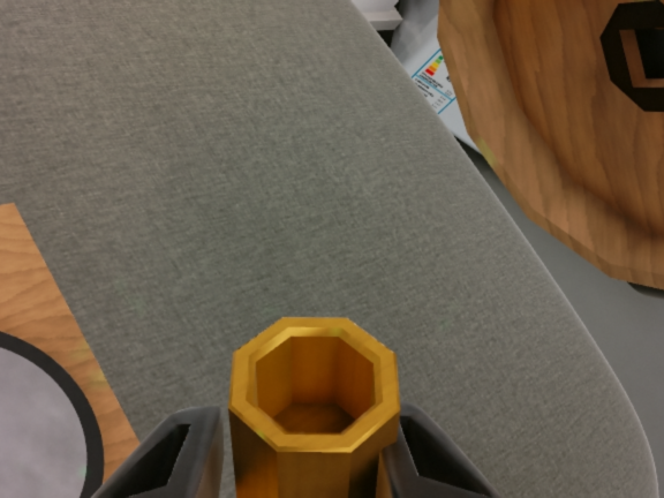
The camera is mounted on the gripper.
Quick one: depth of the socket at x=331, y=423 (centimetres)?

Maybe 9.4 centimeters.

Quick one: depth of pixel x=621, y=164 (centimetres)?

Maybe 15.1 centimeters.

Quick one: depth of pixel x=149, y=415 (centimetres)?

Maybe 38.0 centimeters.

